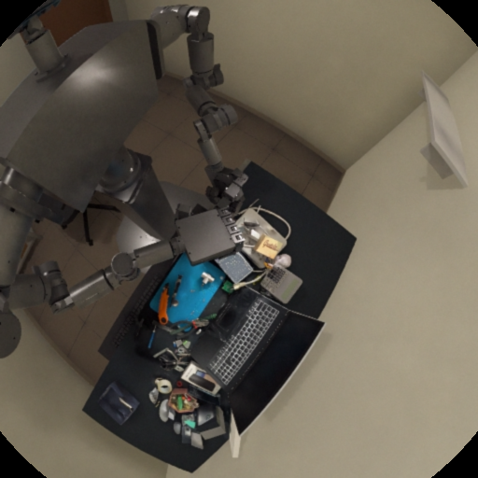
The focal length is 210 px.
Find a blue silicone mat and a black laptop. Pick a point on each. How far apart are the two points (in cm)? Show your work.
Blue silicone mat: pixel (184, 291), depth ~ 81.3 cm
Black laptop: pixel (258, 335), depth ~ 69.0 cm
Offset in the image plane ~ 31.4 cm
Depth offset = 81.3 - 69.0 = 12.3 cm
Straight-line distance = sqrt(offset in the image plane**2 + depth offset**2) = sqrt(31.4**2 + 12.3**2) = 33.7 cm
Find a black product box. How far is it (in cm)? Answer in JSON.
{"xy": [209, 414], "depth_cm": 62.3}
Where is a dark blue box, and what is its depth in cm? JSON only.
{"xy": [111, 405], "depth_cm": 64.1}
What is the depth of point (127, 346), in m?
0.730
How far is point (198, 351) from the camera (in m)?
0.744
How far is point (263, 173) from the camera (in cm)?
97.1
